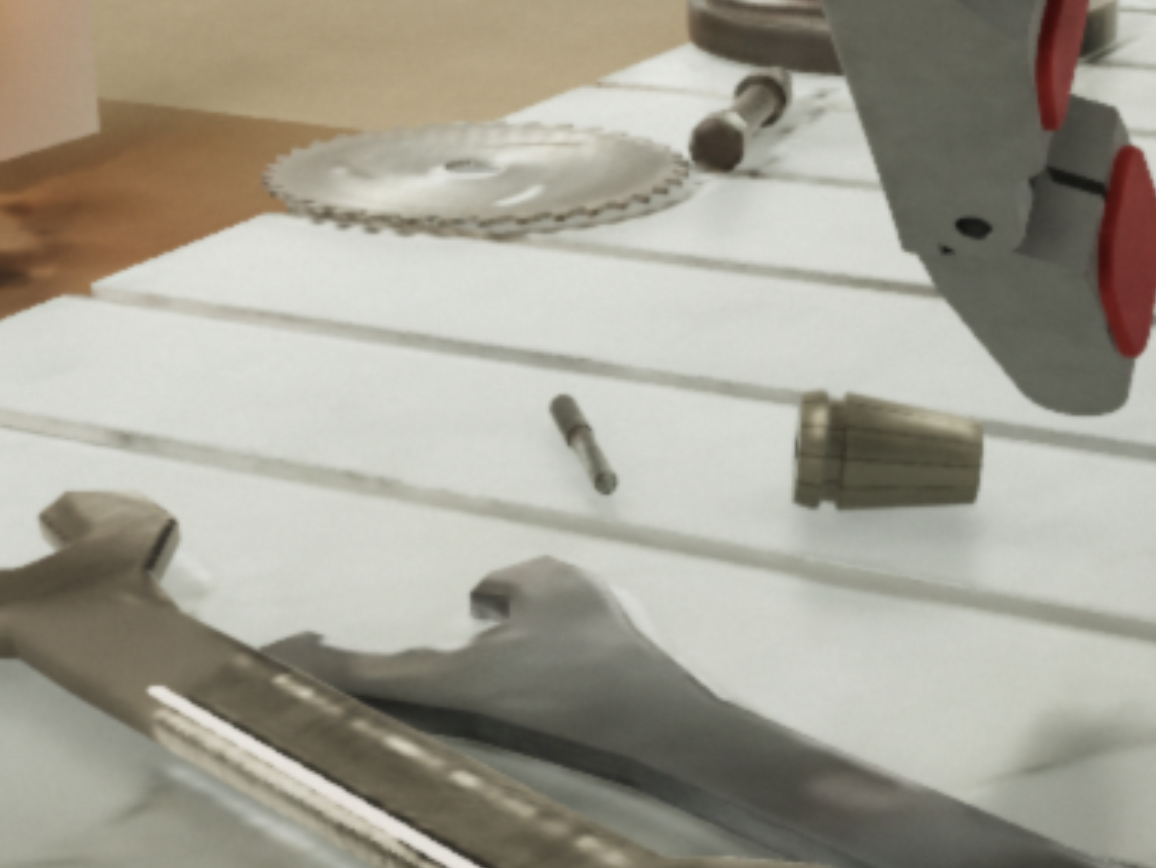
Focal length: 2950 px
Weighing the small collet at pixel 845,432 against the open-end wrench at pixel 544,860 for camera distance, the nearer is the open-end wrench.
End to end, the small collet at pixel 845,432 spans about 0.03 metres.
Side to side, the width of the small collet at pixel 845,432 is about 0.02 metres.
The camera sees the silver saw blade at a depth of 0.80 metres.
